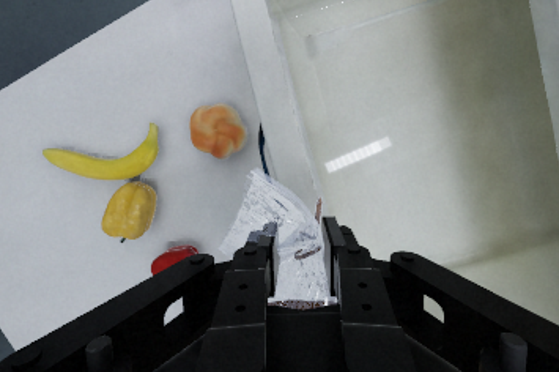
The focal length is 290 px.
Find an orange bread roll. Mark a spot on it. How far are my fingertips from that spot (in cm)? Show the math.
Where the fingertips would meet: pixel (301, 240), depth ≈ 14.7 cm
Orange bread roll: pixel (216, 130), depth ≈ 47.6 cm
Forward = object depth - fingertip depth = 47.6 - 14.7 = 32.9 cm
Right of the fingertips ≈ -13.1 cm
Down from the fingertips ≈ -8.2 cm
Distance = √(forward² + right² + down²) = √(32.9² + (-13.1)² + (-8.2)²) = 36.3 cm
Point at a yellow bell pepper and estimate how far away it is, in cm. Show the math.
Location: (129, 218)
Opposite edges: (117, 237), (144, 183)
Size in pixels = √((144 - 117)² + (237 - 183)²) = 60 px
Real size ≈ 9.3 cm
Distance from the camera = focal length · real size / size in pixels = 290 · 9.3 / 60 = 45.0 cm
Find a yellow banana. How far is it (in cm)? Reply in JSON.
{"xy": [104, 166], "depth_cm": 48.1}
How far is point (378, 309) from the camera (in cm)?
6.9
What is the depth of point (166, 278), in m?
0.093
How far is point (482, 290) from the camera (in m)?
0.083
